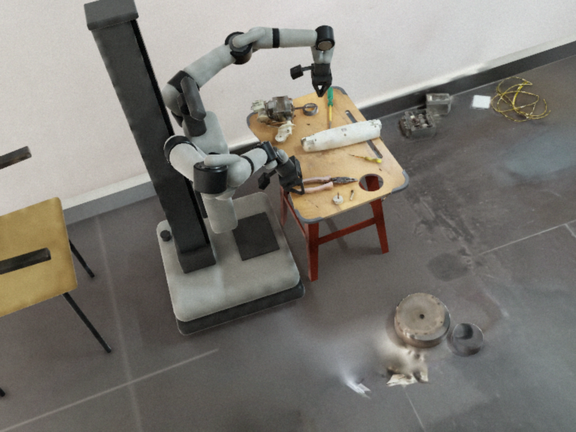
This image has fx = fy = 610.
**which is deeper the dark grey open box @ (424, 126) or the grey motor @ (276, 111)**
the dark grey open box

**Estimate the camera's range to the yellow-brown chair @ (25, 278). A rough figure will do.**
approx. 2.0 metres

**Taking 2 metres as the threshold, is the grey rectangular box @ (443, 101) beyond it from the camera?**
yes

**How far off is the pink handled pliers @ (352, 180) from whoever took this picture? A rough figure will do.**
approx. 2.0 metres

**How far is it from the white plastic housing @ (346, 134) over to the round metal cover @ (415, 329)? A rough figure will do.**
approx. 0.7 metres

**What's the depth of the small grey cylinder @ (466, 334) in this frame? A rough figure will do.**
approx. 2.1 metres

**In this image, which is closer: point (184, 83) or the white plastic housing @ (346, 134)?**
point (184, 83)

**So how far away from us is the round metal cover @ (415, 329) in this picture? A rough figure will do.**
approx. 2.1 metres

